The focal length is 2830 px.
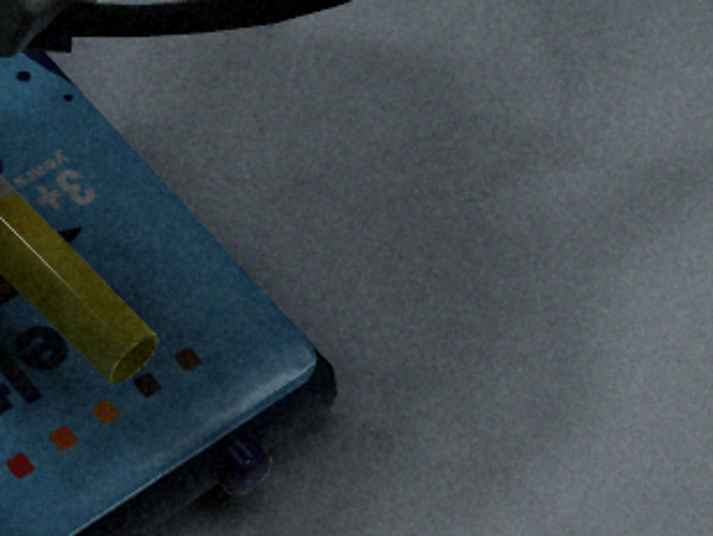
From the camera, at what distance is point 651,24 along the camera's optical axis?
28.60 inches

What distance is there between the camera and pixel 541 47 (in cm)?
71.6

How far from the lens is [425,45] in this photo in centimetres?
71.0

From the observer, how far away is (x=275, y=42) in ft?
2.31

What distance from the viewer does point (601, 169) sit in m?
0.70

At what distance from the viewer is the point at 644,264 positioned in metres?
0.68

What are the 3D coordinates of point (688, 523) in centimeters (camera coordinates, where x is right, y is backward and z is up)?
(7.5, -64.2, -5.7)

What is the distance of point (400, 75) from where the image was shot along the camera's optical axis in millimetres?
703

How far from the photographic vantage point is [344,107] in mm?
694

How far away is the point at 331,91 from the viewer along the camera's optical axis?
2.286 feet
